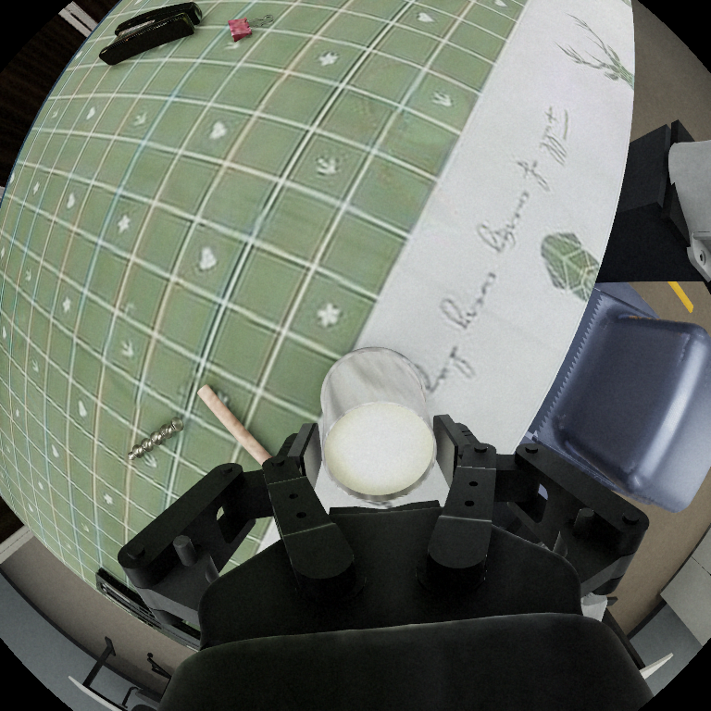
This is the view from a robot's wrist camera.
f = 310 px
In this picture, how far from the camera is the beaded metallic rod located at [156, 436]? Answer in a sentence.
The camera is 219 mm from the beaded metallic rod located at [156, 436].
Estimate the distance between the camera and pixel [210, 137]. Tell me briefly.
186 mm, roughly.
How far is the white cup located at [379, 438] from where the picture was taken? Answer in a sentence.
It's 137 mm away.
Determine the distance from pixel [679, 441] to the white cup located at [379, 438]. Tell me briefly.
Looks like 343 mm.
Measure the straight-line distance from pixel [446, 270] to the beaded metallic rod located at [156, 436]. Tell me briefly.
Straight line: 261 mm.
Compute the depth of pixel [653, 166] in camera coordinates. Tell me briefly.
188 mm from the camera.
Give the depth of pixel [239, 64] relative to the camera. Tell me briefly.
Looks like 172 mm.
